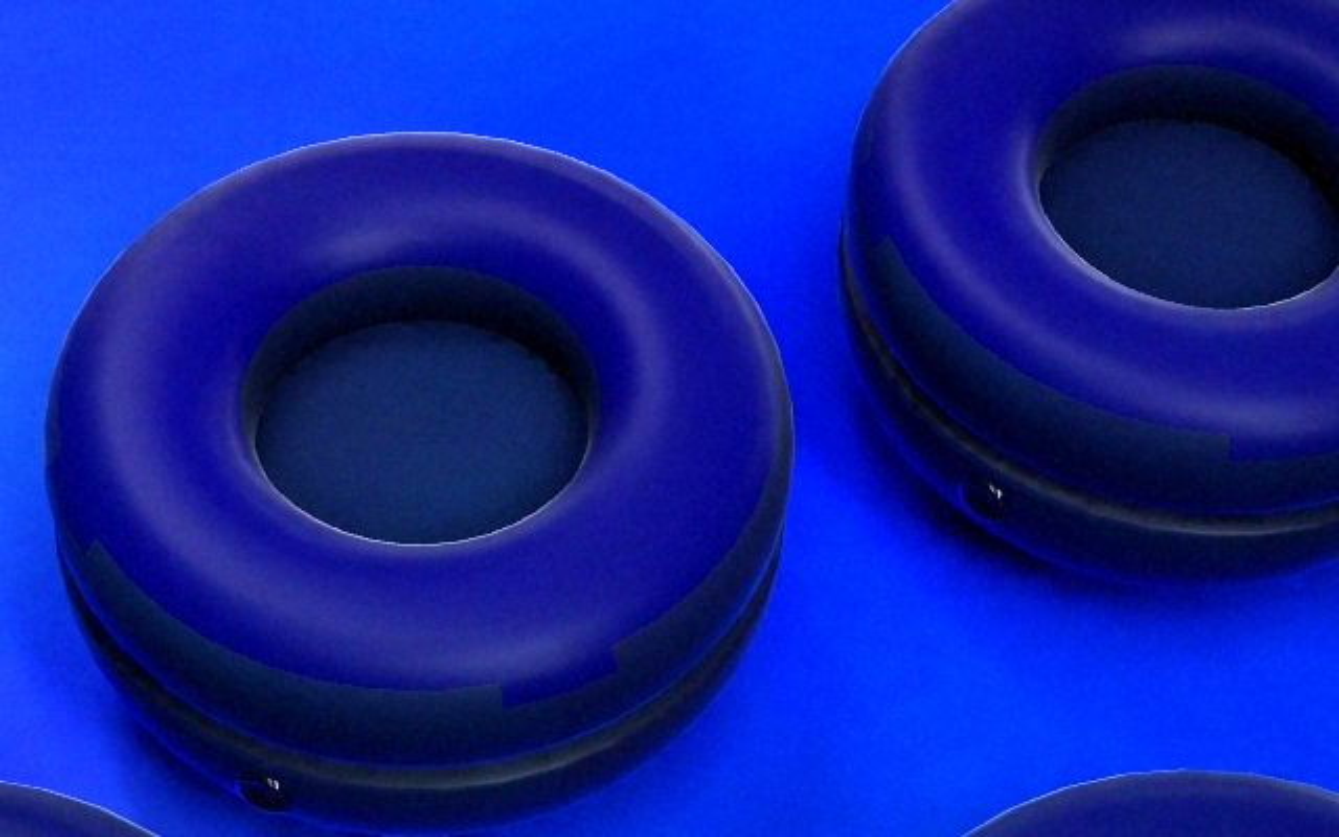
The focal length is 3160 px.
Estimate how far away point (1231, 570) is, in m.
0.356
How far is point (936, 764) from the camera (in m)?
0.361
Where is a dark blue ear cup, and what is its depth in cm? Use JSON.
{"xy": [436, 392], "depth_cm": 34.9}
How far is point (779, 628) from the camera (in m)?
0.372
